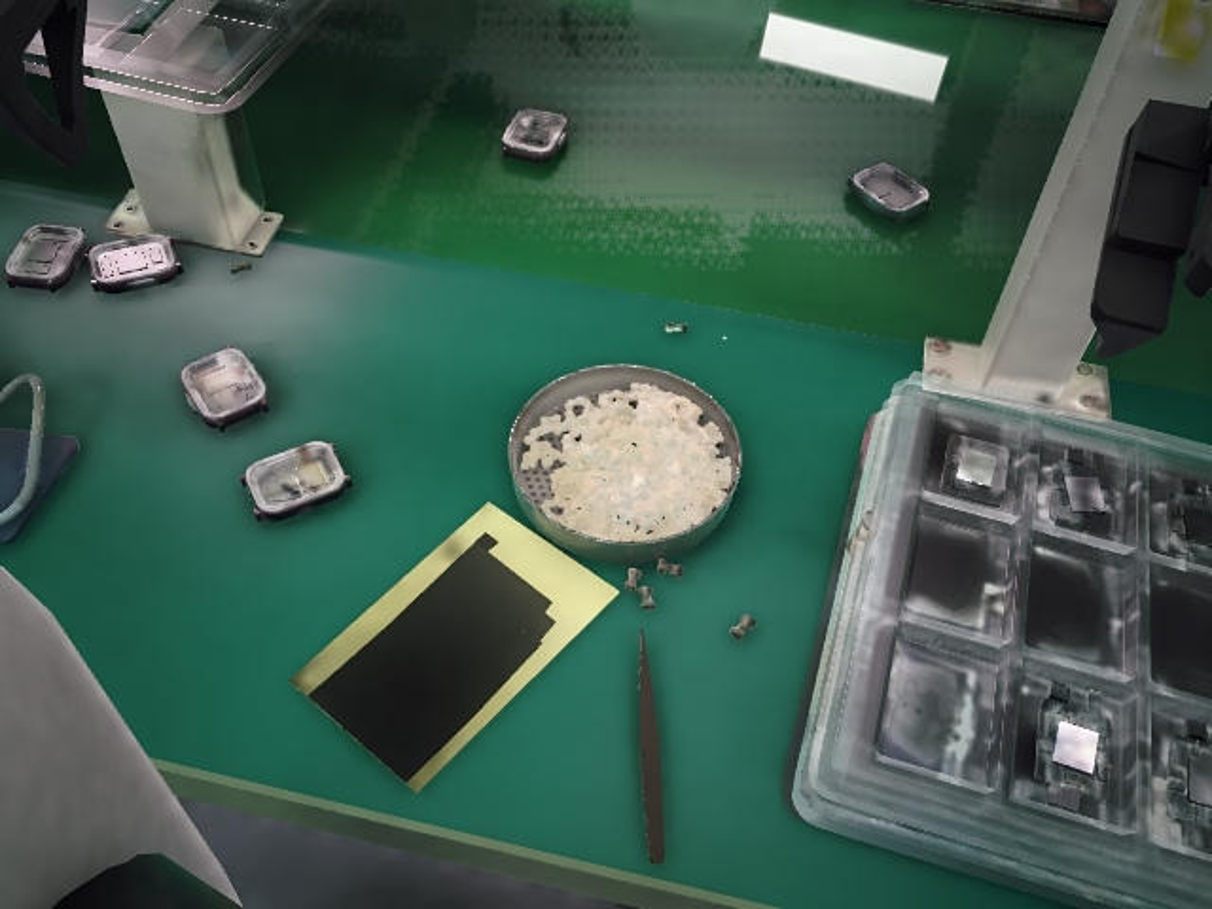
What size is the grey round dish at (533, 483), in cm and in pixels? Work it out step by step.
Physical size ≈ 11.7 cm
Edge pixels: (509, 463), (741, 463)
Size in pixels = 741 - 509 = 232 px
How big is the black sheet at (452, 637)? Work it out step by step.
Physical size ≈ 12.7 cm
Edge pixels: (353, 736), (548, 543)
Size in pixels = sqrt((548 - 353)^2 + (736 - 543)^2) = 274 px
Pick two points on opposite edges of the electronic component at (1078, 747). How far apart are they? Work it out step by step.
Physical size ≈ 2.9 cm
Edge pixels: (1036, 745), (1109, 749)
Size in pixels = sqrt((1109 - 1036)^2 + (749 - 745)^2) = 73 px
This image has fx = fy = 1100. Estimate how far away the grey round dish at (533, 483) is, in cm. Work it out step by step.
Distance from the camera = focal length * physical size / size in pixels = 1100 * 11.7 / 232 = 55.5 cm
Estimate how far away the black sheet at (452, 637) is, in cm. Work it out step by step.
Distance from the camera = focal length * physical size / size in pixels = 1100 * 12.7 / 274 = 51.0 cm
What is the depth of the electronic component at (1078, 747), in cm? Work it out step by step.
Distance from the camera = focal length * physical size / size in pixels = 1100 * 2.9 / 73 = 43.7 cm
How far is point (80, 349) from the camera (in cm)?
60.6
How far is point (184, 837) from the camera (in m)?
0.135
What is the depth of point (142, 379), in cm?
59.4
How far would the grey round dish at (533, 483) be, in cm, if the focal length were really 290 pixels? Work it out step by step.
Distance from the camera = focal length * physical size / size in pixels = 290 * 11.7 / 232 = 14.6 cm
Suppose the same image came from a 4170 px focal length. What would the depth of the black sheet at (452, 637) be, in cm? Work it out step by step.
Distance from the camera = focal length * physical size / size in pixels = 4170 * 12.7 / 274 = 193.3 cm
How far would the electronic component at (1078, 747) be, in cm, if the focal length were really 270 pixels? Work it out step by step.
Distance from the camera = focal length * physical size / size in pixels = 270 * 2.9 / 73 = 10.7 cm
